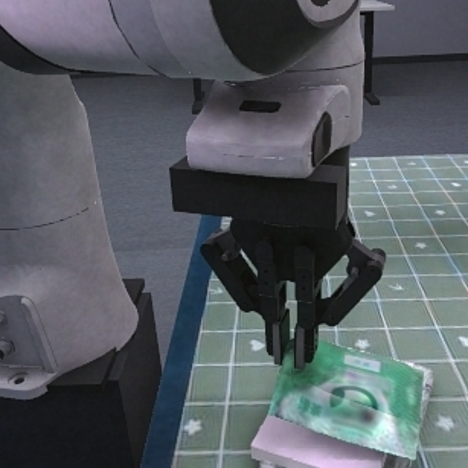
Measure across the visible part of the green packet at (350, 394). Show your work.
Actual size ~ 10.5 cm
Opposite edges: (277, 375), (420, 413)
Apparent size = sqrt((420 - 277)**2 + (413 - 375)**2) = 148 px
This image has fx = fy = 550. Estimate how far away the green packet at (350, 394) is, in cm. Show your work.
Distance = focal length * actual size / apparent size = 550 * 10.5 / 148 = 39.0 cm
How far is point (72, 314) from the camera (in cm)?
48.4
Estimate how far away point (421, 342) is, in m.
0.520
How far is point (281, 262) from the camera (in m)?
0.373
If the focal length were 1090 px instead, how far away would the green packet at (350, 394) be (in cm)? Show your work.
Distance = focal length * actual size / apparent size = 1090 * 10.5 / 148 = 77.3 cm
